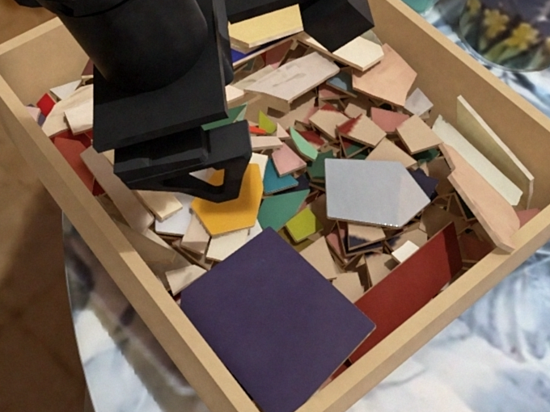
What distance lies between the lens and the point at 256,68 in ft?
1.850

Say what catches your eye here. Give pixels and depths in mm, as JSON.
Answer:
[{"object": "grey tile", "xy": [382, 195], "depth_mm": 464}]

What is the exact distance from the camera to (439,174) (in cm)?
50.3

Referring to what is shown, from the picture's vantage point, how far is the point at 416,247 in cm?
45.4

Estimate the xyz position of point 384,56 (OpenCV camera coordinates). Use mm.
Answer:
(85, -117, 531)

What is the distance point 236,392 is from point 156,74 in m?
0.170

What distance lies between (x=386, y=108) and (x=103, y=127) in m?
0.305

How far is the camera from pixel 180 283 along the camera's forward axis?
42.8cm

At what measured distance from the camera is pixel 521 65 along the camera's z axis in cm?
59.5

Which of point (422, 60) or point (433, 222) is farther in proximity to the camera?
point (422, 60)

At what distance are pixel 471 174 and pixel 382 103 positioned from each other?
0.108m

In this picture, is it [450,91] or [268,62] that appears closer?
[450,91]

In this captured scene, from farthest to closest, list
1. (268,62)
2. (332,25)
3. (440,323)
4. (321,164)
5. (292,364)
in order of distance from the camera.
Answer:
(268,62) → (321,164) → (440,323) → (292,364) → (332,25)

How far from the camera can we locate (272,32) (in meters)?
0.522

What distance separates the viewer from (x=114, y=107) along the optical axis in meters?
0.316

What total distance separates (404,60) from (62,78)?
26.9cm

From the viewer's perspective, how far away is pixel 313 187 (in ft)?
1.650

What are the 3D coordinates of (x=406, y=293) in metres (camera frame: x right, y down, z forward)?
(0.083, 0.056, 0.439)
